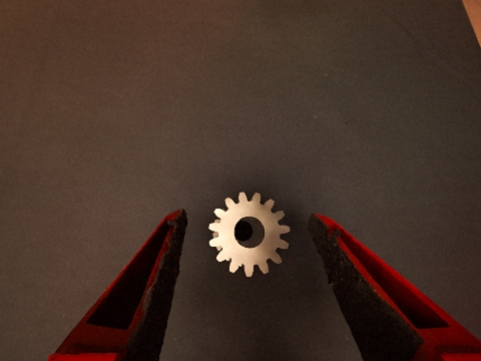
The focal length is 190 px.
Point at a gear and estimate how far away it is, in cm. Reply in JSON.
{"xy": [267, 218], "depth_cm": 9.7}
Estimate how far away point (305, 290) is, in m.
0.135
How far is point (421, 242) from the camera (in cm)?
14.4
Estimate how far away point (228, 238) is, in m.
0.095
